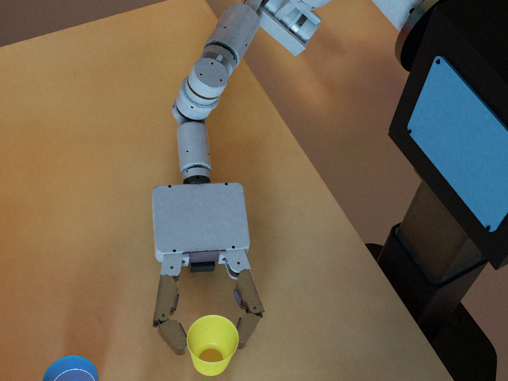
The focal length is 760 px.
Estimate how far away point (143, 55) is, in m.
1.587
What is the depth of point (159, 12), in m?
1.664
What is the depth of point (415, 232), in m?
1.315
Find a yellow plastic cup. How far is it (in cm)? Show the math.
Position in the image: (203, 341)
Edge pixels: (196, 369), (224, 317)
Size in pixels = √((224 − 196)² + (369 − 317)²) = 59 px
True size ≈ 9.5 cm
Depth = focal length × true size / size in pixels = 760 × 9.5 / 59 = 122.4 cm
